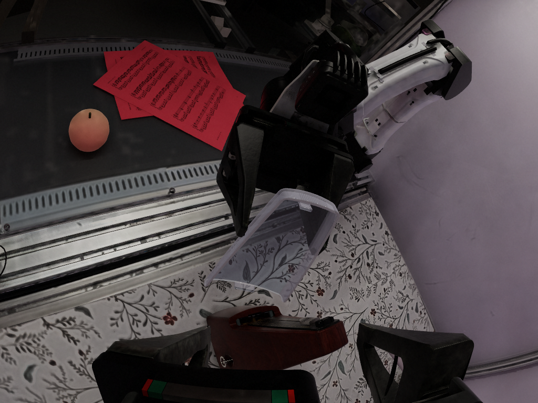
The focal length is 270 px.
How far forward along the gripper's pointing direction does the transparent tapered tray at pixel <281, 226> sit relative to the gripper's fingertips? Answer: 4.7 cm.
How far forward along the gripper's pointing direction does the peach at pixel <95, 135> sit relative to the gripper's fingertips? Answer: 20.6 cm.
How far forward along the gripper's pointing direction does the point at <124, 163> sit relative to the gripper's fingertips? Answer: 26.3 cm.
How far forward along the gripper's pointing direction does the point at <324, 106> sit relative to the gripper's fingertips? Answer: 3.7 cm.
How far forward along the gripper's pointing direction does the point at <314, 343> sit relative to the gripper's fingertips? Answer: 7.5 cm.
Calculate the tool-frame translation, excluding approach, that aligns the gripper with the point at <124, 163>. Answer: 24.4 cm to the left, 12.3 cm up.
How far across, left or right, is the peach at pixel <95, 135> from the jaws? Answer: 26.5 cm to the left.
